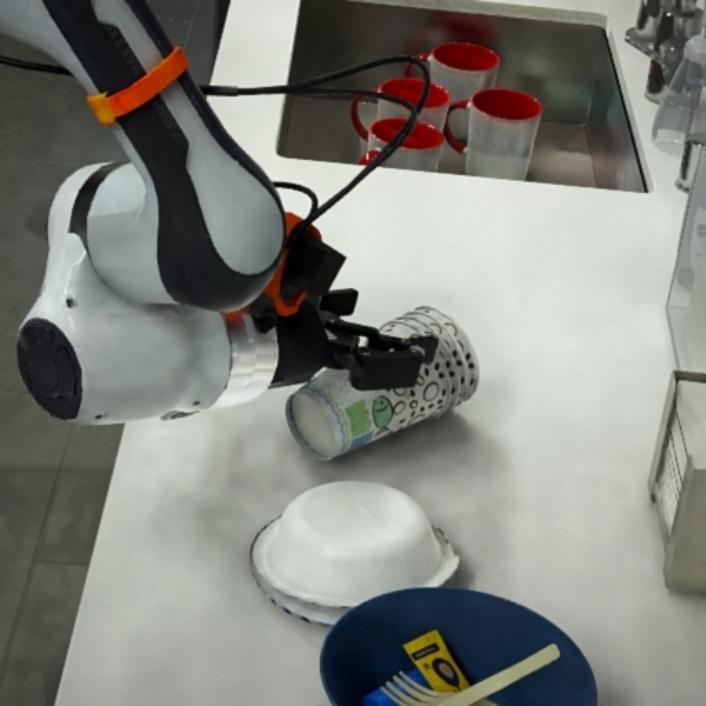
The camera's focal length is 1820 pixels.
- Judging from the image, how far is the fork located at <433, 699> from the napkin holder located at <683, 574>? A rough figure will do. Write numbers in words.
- Ten inches
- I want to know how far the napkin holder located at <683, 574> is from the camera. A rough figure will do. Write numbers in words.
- Fifty-three inches
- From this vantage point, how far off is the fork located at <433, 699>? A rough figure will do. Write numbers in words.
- Forty-six inches
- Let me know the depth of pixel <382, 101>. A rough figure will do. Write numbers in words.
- Ninety inches
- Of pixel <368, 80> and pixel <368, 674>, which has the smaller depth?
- Pixel <368, 674>
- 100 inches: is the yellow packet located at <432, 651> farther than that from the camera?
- No
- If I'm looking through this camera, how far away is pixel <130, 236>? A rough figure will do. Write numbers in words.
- Forty-six inches
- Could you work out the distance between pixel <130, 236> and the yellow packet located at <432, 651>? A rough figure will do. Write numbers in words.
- Thirteen inches
